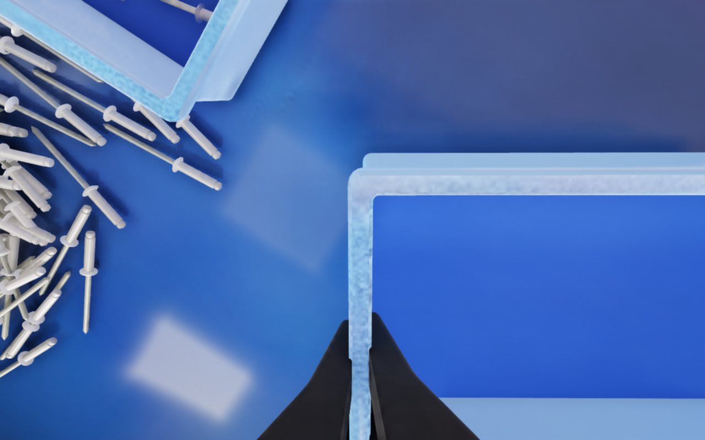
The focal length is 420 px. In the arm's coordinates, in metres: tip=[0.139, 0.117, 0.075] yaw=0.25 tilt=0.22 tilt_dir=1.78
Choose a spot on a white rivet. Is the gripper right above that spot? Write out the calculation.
White rivet: at (38, 189)
Where the gripper would land: (357, 261)
Offset right in the picture ≈ -0.114 m
Offset up in the picture ≈ 0.031 m
Picture right, in the arm's axes = (cos(yaw), sin(yaw)) = (cos(0.25), sin(0.25)) = (0.969, 0.247)
Picture up, in the arm's axes = (-sin(yaw), cos(yaw)) = (-0.247, 0.969)
Move = offset right × picture right + offset up × picture up = -0.114 × (0.969, 0.247) + 0.031 × (-0.247, 0.969) = (-0.118, 0.002) m
Goal = tip + move = (0.139, 0.117) + (-0.118, 0.002) = (0.021, 0.119) m
Length of the move = √((-0.118)² + 0.002²) = 0.118 m
Lined up (within 0.02 m)? 0.118 ≥ 0.02, so no
